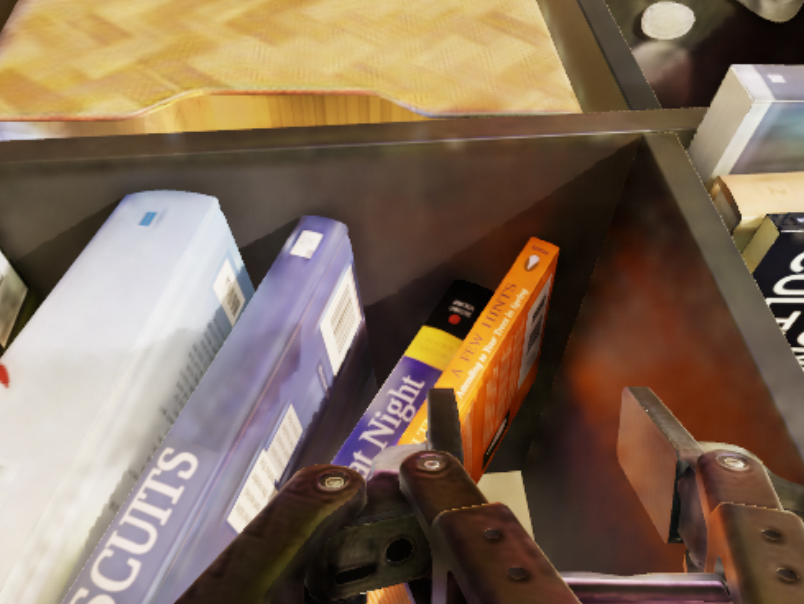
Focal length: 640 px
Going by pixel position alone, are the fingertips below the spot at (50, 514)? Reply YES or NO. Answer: NO.
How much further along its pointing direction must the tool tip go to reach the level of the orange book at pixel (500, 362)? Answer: Around 14.2 centimeters.
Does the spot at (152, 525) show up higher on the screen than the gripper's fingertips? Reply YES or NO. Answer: NO.
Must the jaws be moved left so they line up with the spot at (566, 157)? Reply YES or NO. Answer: NO.
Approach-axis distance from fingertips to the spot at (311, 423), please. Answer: Around 13.6 centimeters.
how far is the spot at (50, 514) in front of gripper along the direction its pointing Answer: Around 2.4 centimeters.
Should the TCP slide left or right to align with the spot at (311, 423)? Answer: Left.
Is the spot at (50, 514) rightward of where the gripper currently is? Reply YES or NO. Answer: NO.
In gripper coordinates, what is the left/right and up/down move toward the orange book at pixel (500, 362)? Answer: Right 1.0 centimeters, down 3.8 centimeters.
